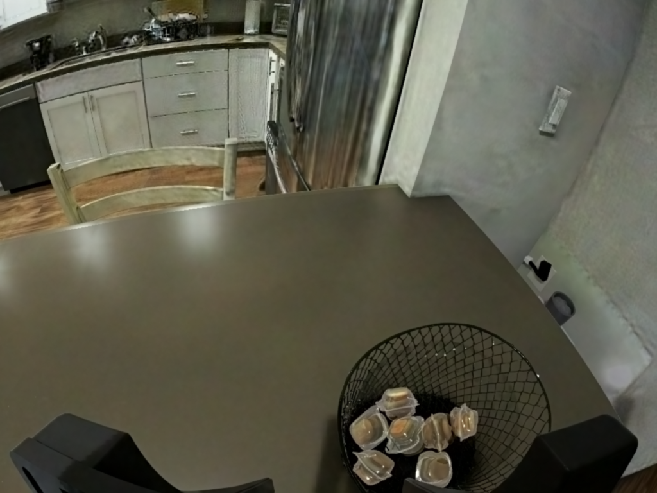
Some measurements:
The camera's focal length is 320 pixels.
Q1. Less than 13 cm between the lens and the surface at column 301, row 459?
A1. no

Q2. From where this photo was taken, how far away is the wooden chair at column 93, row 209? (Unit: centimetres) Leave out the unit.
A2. 61.2

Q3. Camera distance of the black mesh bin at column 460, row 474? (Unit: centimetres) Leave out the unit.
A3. 26.0

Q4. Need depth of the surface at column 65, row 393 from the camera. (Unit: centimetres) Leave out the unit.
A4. 25.5

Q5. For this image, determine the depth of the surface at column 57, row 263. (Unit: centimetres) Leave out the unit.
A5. 38.1

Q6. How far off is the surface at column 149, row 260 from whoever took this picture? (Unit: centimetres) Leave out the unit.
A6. 42.1

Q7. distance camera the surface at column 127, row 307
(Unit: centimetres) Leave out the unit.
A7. 35.8

